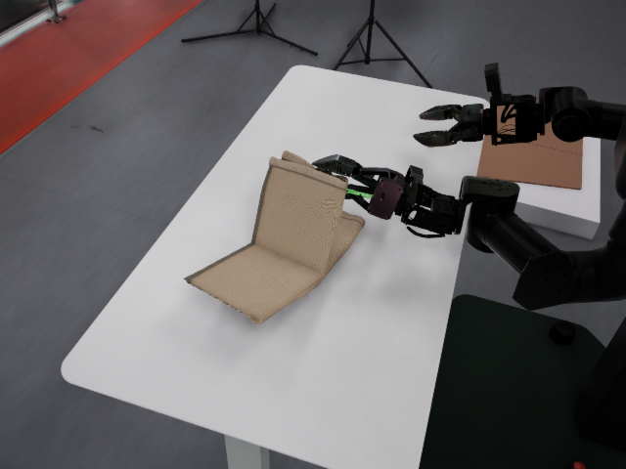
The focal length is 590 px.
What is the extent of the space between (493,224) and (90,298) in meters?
1.585

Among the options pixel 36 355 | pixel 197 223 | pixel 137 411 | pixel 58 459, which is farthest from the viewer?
pixel 36 355

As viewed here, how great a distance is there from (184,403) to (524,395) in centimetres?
96.0

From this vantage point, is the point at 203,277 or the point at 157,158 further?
the point at 157,158

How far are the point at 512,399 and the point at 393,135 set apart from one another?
744 mm

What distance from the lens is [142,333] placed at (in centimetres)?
102.8

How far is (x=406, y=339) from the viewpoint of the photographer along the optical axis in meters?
1.040

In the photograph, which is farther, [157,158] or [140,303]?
[157,158]

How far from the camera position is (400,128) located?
5.101 feet

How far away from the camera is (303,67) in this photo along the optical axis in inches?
70.44

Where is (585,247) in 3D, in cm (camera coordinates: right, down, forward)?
(110.2, 5.3, 237.7)

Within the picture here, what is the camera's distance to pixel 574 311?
212.7 cm

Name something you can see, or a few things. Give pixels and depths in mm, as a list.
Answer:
- long tan folded strip [296, 189]: 1110 mm
- white box [571, 217]: 2381 mm

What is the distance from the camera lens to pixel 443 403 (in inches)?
58.54

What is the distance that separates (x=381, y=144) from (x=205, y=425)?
862 mm

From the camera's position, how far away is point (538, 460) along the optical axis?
4.533ft

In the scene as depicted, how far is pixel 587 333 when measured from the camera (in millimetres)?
1671

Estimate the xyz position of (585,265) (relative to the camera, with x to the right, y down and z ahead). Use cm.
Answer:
(38.4, 4.3, 82.8)
